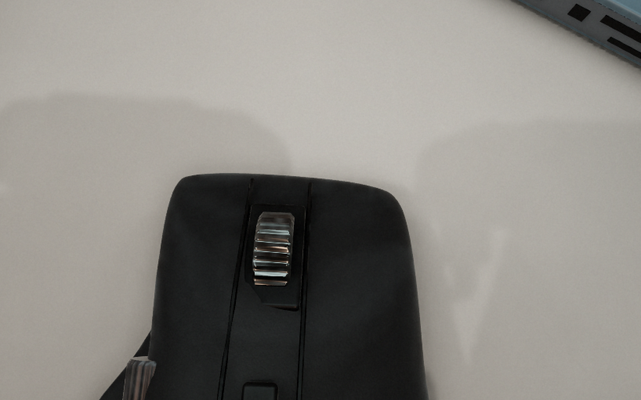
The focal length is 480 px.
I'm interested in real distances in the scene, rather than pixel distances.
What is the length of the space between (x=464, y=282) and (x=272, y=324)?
7.0cm

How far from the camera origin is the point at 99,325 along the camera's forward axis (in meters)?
0.133

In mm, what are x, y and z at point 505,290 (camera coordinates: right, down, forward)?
(53, 26, 137)

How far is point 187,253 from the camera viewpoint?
0.098 m

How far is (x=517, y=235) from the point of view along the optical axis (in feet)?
0.461

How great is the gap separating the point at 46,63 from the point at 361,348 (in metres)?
0.129

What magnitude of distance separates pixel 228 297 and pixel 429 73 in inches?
3.86

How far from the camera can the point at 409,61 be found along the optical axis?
15.2 cm

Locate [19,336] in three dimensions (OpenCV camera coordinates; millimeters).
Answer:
(-82, 37, 132)

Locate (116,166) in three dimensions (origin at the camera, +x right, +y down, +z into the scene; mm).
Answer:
(-60, -10, 143)

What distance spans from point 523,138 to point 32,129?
148 mm

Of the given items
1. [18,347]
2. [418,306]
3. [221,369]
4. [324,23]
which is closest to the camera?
[221,369]

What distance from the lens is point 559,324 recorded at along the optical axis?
5.33 inches

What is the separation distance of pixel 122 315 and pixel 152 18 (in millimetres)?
91

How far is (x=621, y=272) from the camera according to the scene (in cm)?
13.9

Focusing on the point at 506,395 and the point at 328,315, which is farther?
the point at 506,395

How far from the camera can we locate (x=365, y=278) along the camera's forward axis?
101 mm

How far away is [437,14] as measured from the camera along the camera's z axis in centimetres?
15.5

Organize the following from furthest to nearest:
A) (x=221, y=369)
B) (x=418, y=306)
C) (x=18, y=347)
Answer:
(x=18, y=347), (x=418, y=306), (x=221, y=369)

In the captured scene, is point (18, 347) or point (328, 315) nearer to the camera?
point (328, 315)

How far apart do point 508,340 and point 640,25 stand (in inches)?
3.90

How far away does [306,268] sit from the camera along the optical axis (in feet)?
0.315
